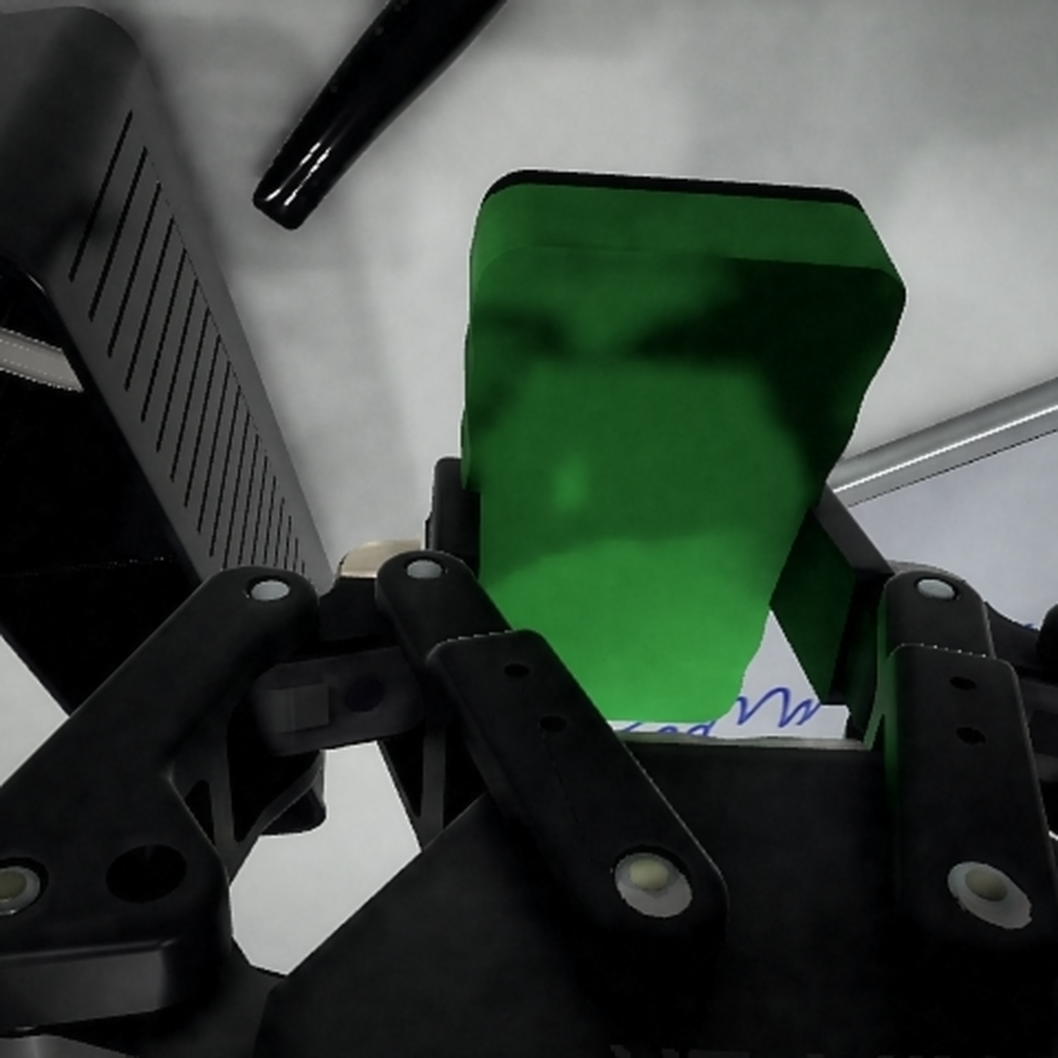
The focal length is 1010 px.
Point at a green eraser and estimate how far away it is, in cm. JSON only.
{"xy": [651, 521], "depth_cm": 15.6}
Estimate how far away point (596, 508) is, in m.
0.154
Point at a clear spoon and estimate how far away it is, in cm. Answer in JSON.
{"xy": [14, 353], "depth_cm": 23.8}
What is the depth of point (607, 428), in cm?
14.2
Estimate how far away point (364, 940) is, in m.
0.077
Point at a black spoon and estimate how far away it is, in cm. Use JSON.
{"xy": [336, 144], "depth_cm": 28.2}
